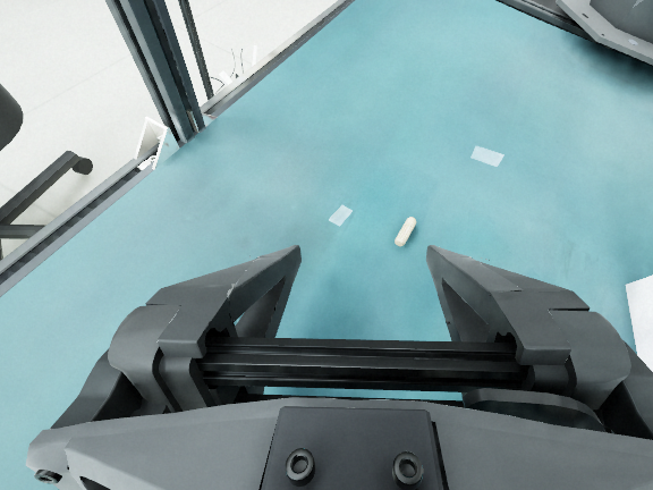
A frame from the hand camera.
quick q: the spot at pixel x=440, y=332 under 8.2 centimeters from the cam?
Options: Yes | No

No

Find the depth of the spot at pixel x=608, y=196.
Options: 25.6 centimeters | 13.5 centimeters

25.6 centimeters

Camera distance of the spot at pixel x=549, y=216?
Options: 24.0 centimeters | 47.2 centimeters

24.0 centimeters

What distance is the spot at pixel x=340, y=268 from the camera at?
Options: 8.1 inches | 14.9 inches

8.1 inches

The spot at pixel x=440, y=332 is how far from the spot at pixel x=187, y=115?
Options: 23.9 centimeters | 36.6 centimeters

23.9 centimeters

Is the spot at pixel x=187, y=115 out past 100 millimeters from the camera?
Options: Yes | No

Yes

